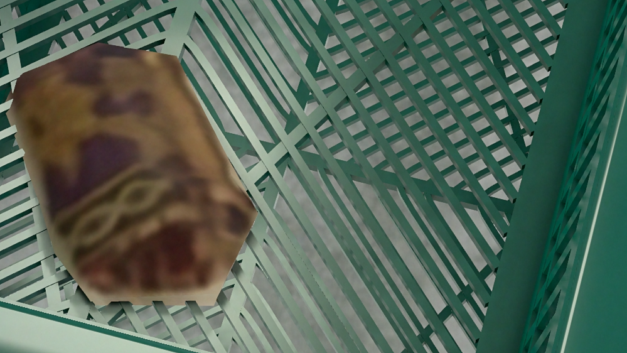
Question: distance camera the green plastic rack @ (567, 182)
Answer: 53.7 centimetres.

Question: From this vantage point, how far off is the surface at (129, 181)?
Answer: 53.0 centimetres.

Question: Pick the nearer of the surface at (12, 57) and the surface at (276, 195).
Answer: The surface at (12, 57).

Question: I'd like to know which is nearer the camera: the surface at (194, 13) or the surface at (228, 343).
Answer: The surface at (194, 13).

